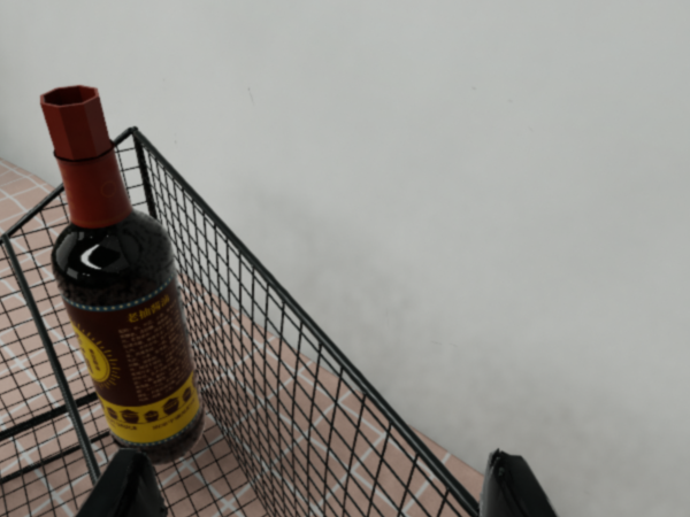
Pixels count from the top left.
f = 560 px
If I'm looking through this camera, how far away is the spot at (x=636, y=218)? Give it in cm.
It's about 25.6 centimetres away.
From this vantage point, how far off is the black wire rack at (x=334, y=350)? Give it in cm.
18.8 centimetres or so.
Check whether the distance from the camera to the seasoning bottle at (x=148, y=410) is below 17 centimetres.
no
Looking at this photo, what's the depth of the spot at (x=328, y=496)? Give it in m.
I'd estimate 0.394 metres.
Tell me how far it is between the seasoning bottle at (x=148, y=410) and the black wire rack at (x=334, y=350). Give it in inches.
I'd say 7.4 inches.
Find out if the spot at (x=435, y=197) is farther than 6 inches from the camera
yes
